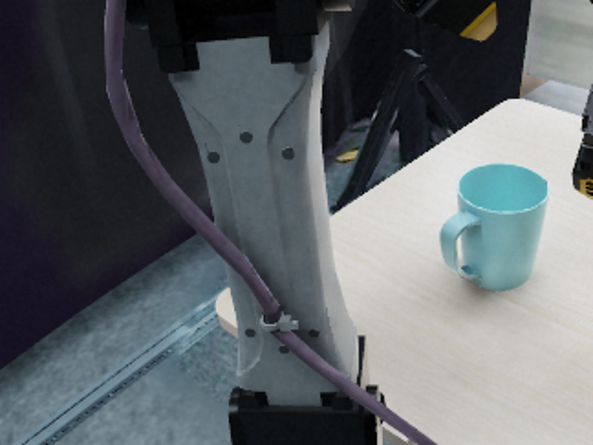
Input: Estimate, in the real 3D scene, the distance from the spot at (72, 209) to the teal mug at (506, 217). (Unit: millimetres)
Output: 1257mm
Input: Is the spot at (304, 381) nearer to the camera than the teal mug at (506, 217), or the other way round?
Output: the spot at (304, 381)
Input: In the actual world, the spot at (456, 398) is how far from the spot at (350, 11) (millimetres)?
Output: 1915mm
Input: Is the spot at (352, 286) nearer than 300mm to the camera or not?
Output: no
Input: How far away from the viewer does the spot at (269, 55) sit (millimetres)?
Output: 237mm
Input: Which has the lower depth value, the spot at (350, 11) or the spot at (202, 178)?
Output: the spot at (202, 178)
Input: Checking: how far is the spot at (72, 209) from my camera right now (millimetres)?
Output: 1547mm
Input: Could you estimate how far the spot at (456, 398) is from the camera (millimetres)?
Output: 505mm
